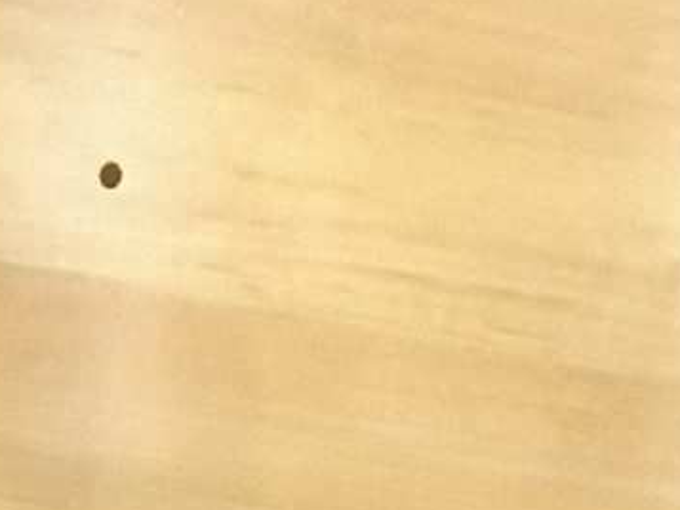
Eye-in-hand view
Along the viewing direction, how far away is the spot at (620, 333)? It's about 304 millimetres away.
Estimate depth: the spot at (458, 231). It's 297 millimetres away.
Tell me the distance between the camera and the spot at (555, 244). Maybe 299 millimetres.
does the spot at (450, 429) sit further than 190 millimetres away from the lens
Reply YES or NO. YES
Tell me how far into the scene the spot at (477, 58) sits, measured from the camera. The spot at (477, 58) sits about 291 millimetres away.
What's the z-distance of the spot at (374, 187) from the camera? 293 millimetres, roughly.
